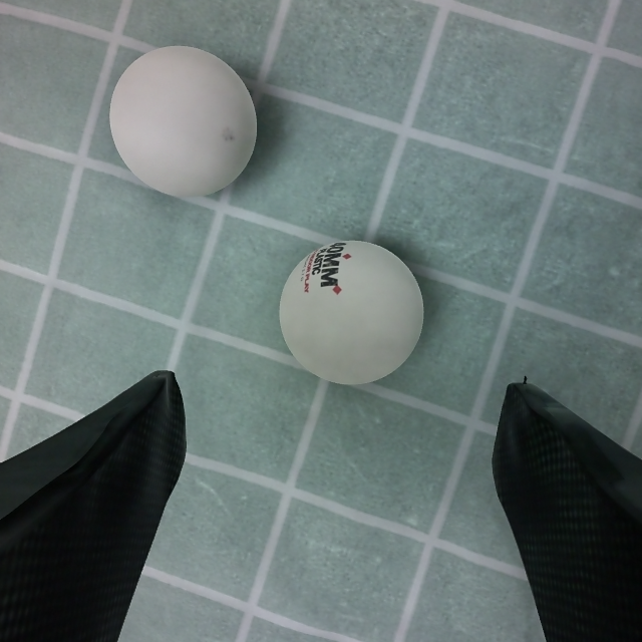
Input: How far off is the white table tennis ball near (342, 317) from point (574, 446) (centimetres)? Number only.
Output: 6.6
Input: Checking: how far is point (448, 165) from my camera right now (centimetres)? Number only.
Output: 17.7
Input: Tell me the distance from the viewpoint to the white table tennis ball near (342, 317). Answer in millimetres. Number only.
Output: 142
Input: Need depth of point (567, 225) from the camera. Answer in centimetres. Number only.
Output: 17.5
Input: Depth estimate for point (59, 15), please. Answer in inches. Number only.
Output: 7.1
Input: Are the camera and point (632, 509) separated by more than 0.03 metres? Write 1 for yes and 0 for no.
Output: 1
